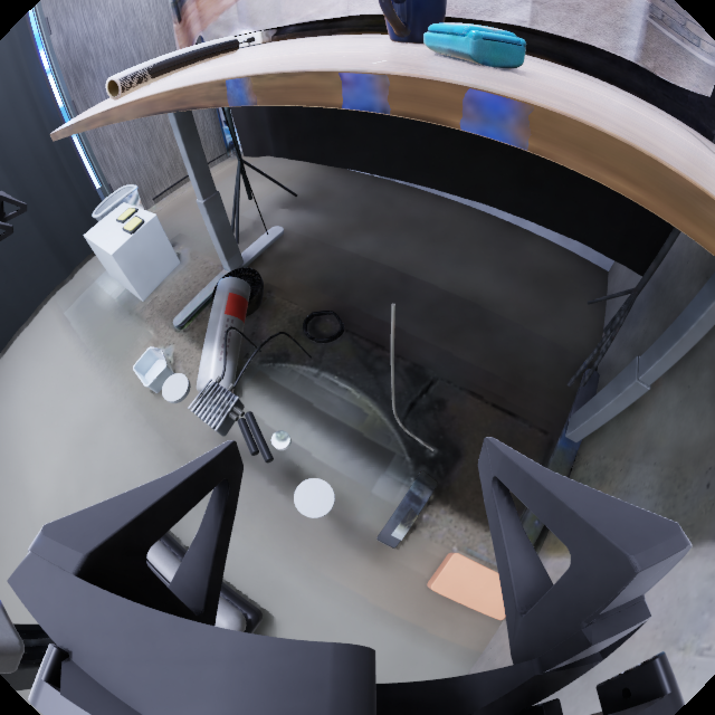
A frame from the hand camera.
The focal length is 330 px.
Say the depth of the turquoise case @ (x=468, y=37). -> 13.9 cm
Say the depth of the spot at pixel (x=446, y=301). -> 117.6 cm
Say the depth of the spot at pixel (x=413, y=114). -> 12.9 cm
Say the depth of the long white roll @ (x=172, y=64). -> 34.1 cm
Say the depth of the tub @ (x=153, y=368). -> 106.4 cm
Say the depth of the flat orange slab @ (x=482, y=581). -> 62.8 cm
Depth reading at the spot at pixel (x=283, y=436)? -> 59.9 cm
